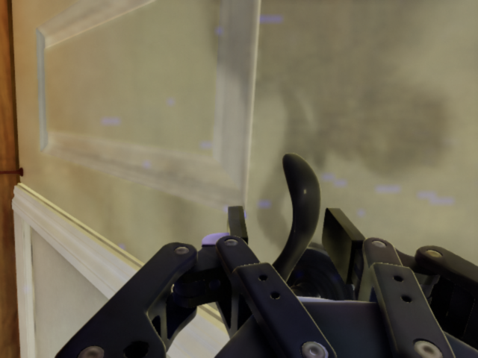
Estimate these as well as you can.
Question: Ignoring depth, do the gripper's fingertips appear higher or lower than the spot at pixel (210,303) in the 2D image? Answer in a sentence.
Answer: The gripper's fingertips are higher in the 2D image.

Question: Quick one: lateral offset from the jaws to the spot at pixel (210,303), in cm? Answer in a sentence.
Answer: The lateral move that lines the hand up with the spot at pixel (210,303) is 4.6 centimetres left.

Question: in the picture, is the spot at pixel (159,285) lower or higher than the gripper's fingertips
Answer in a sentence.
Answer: In the picture, the spot at pixel (159,285) appears lower than the gripper's fingertips.

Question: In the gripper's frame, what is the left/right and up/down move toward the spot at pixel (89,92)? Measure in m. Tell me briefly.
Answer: It's 0.234 metres left and 0.054 metres up.

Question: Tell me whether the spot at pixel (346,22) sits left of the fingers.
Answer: No

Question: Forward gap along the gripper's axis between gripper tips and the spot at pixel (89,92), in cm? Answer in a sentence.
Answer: The spot at pixel (89,92) lies ahead of the gripper tips, along the gripper axis, by 36.0 centimetres.

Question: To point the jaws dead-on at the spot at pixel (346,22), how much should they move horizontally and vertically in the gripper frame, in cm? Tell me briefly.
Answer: It's 4.7 centimetres right and 10.7 centimetres up.

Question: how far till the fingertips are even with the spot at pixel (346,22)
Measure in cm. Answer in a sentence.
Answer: Projected onto the approach axis, the distance from the fingertips to the spot at pixel (346,22) comes to 6.2 centimetres.

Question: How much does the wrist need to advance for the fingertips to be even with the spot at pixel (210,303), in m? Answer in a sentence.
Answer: The approach-axis offset between the TCP and the spot at pixel (210,303) is 0.109 metres.

